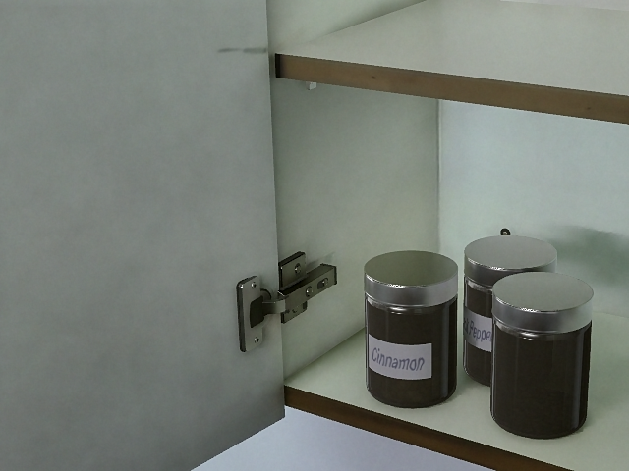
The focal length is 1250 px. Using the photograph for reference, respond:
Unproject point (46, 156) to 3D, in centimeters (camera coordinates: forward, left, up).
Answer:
(84.3, 18.1, 5.3)

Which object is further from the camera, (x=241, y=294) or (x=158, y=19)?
(x=241, y=294)

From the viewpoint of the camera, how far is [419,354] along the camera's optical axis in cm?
101.9

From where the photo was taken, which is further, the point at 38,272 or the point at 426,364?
the point at 426,364

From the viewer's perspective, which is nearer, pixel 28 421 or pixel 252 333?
pixel 28 421

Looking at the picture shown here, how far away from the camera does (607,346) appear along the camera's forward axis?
114.1cm

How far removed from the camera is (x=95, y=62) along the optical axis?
85.8cm

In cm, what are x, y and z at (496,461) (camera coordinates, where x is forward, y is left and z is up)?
(98.3, -14.3, -17.8)

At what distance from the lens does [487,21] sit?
1.086 meters

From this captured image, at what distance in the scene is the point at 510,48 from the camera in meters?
0.985

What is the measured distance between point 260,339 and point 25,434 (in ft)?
0.776

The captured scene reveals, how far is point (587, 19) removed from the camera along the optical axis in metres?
1.078

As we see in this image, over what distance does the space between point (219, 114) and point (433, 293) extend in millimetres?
224

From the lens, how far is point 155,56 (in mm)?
897

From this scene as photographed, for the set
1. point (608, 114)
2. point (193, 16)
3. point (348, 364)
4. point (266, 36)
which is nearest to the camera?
point (608, 114)

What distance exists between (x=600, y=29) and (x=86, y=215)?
0.455 m

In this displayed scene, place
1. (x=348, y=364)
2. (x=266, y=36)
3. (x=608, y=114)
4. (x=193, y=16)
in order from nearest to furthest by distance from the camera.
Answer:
(x=608, y=114)
(x=193, y=16)
(x=266, y=36)
(x=348, y=364)

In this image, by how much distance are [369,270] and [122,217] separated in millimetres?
227

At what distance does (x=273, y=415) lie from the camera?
1.086 m

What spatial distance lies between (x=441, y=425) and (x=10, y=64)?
45.2cm

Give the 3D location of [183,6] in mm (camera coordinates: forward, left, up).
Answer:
(907, 95, 167)

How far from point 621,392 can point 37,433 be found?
487 mm

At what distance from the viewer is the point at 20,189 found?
2.731 ft
